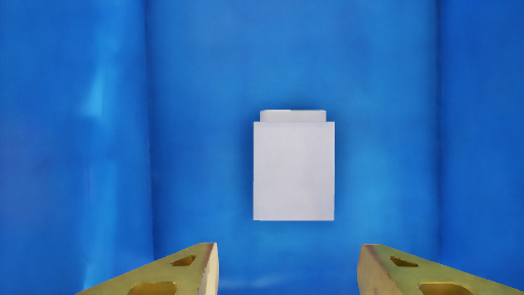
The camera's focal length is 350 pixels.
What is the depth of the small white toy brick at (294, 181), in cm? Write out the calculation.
Actual size: about 4.3 cm
Edge pixels: (294, 110), (294, 220)
Apparent size = 220 - 110 = 110 px
Distance from the camera = focal length * actual size / apparent size = 350 * 4.3 / 110 = 13.7 cm
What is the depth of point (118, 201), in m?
0.117
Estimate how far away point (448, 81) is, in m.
0.142
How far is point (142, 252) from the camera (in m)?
0.138
